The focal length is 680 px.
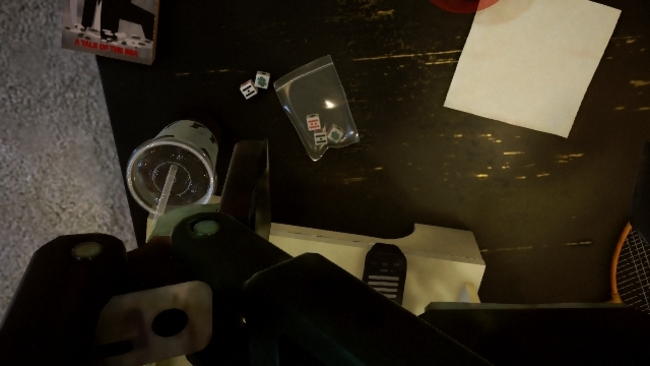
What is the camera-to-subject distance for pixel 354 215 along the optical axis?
35.66 inches

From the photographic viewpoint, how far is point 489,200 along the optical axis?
0.901m

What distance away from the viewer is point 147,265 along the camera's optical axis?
11.2 cm

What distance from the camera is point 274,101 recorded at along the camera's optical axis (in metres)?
0.839

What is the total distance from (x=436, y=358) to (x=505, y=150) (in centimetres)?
82.6

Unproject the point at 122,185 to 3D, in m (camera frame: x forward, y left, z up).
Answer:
(1.314, 0.393, -0.005)

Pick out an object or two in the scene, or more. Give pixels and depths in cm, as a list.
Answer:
- white paper [505, 65]: 82.3 cm
- drinking straw [161, 201]: 67.7 cm
- small clear bag [335, 127]: 83.6 cm
- orange badminton racket [615, 294]: 94.7 cm

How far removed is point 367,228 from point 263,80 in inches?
9.72

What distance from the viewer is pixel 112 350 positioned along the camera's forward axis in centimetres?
10.8

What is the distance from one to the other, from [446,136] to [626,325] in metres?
0.780

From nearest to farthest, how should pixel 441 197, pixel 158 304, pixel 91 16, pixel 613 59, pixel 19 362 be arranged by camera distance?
pixel 19 362
pixel 158 304
pixel 91 16
pixel 613 59
pixel 441 197

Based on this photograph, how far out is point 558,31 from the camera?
807 mm

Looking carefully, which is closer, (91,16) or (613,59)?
(91,16)

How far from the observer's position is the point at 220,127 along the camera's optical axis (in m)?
0.852

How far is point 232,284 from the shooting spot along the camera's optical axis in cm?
9.8

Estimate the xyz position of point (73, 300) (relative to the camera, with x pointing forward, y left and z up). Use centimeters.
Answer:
(9.5, 3.5, -1.6)

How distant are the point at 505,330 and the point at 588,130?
2.733 ft

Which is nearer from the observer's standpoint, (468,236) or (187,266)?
(187,266)
